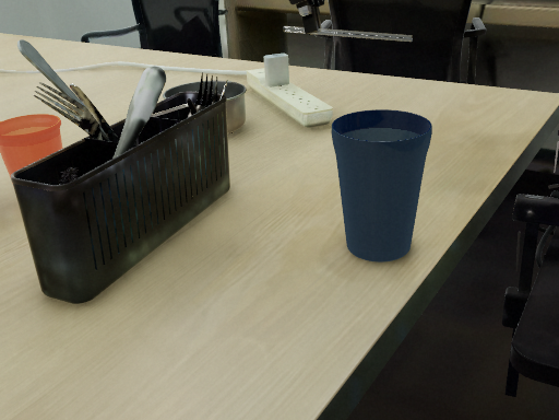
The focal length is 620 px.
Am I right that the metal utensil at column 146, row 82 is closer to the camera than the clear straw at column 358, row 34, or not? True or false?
True
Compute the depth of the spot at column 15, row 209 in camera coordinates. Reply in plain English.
The spot at column 15, row 209 has a depth from the camera of 697 mm.
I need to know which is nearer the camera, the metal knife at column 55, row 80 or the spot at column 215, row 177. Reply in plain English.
Weighing the metal knife at column 55, row 80 against the spot at column 215, row 177 for camera distance, the nearer is the metal knife at column 55, row 80.
